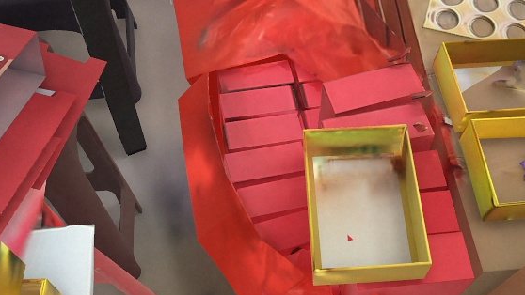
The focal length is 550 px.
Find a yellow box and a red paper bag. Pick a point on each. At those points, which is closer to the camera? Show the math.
Yellow box: at (376, 193), depth: about 64.8 cm
Red paper bag: at (31, 132), depth: about 50.7 cm
Depths: 50.7 < 64.8
Closer: red paper bag
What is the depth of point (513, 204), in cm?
64.5
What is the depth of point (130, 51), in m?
1.11
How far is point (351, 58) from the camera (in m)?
0.90
